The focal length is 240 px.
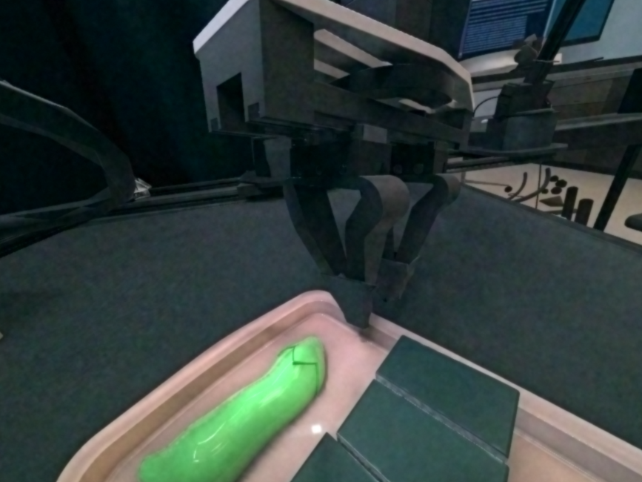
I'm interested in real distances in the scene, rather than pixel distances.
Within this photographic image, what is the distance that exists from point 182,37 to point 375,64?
0.691m

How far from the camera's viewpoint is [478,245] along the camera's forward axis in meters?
0.227

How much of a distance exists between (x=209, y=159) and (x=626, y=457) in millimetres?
786

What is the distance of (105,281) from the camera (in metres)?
0.246

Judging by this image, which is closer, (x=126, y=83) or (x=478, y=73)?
(x=126, y=83)

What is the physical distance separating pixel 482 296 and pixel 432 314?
0.135ft

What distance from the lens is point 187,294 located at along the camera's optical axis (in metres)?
0.209

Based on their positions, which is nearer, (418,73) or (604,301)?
(418,73)

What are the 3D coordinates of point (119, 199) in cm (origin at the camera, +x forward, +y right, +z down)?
(5.9, -5.1, -1.0)

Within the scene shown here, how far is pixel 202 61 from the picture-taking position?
0.071 metres

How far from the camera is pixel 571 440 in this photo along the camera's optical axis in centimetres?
8.3

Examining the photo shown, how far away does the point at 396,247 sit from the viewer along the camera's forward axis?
24.3 centimetres

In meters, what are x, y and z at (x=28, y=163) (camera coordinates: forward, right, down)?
(0.420, -0.521, -0.137)

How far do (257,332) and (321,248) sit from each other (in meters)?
0.073

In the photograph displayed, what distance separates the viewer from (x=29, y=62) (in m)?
0.445

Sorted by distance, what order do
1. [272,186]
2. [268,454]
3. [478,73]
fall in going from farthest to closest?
[478,73] > [272,186] > [268,454]

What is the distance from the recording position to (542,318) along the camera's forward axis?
0.470 ft

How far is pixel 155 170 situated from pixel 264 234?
0.542 meters

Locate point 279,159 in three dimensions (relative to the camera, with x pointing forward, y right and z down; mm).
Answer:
(459, -81, -157)

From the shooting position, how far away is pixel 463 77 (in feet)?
0.305

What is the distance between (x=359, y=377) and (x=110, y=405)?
5.20 inches

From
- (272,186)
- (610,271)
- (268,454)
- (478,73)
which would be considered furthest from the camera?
(478,73)
